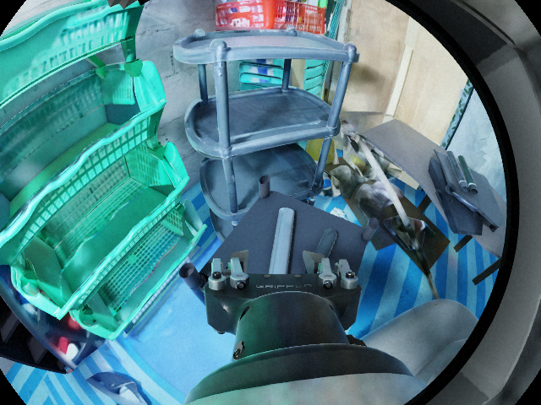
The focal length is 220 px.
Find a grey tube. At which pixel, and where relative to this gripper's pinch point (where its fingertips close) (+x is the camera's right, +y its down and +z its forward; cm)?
(281, 259), offset (1.4, 4.6, 14.3)

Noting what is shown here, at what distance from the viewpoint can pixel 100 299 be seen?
586mm

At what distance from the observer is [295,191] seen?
75.5 cm

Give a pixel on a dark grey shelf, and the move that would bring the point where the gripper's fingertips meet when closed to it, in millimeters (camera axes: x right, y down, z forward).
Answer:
[214,128], offset (-157, -253, 319)

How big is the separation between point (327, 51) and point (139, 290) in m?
0.913

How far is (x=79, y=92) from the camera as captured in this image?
15.92 inches

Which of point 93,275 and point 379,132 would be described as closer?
point 93,275

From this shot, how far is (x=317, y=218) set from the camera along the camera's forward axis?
1.552 feet

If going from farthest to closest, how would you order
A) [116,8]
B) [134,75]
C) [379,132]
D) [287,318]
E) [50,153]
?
1. [379,132]
2. [50,153]
3. [134,75]
4. [116,8]
5. [287,318]

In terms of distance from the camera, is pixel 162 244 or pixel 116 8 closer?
pixel 116 8

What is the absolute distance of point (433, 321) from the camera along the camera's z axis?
401 mm

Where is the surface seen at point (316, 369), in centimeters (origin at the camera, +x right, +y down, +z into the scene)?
(0.9, 3.2, 3.3)

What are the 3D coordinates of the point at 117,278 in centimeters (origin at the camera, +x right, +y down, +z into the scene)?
(-60.1, 29.6, 67.5)

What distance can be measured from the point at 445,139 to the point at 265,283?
1247 millimetres

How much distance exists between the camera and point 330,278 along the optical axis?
0.385ft

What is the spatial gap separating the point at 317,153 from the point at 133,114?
996 mm

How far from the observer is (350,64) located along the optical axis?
40.9cm

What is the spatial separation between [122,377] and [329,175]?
1.259 m

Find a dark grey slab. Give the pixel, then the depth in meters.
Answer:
[478, 202], 0.439 meters

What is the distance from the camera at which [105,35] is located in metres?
0.220
